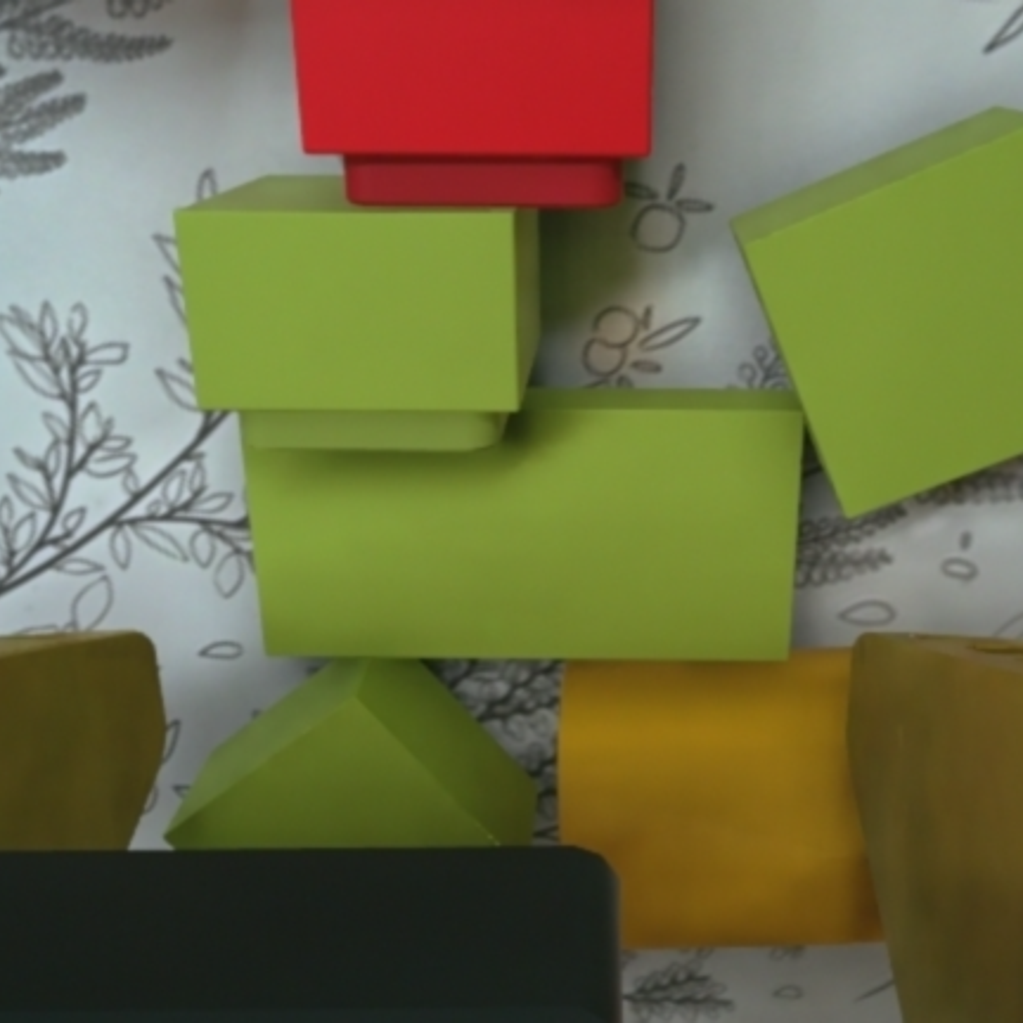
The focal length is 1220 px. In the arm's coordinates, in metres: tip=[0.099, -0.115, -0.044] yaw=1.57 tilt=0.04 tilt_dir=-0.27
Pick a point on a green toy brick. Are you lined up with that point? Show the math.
Green toy brick: pixel (948, 266)
Where the gripper would land: (519, 614)
Error right in the image ~ 0.044 m
Error up in the image ~ 0.043 m
Image right, in the arm's axes = (cos(yaw), sin(yaw)) = (cos(1.57), sin(1.57)) = (0.001, 1.000)
Image up, in the arm's axes = (-sin(yaw), cos(yaw)) = (-1.000, 0.001)
Move = error right * image right + error up * image up = 0.044 * (0.001, 1.000) + 0.043 * (-1.000, 0.001) = (-0.043, 0.044) m
New position = tip + move = (0.099, -0.115) + (-0.043, 0.044) = (0.056, -0.071) m
Length of the move = sqrt((-0.043)**2 + 0.044**2) = 0.062 m
Lined up (within 0.02 m)? 0.062 >= 0.02, so no
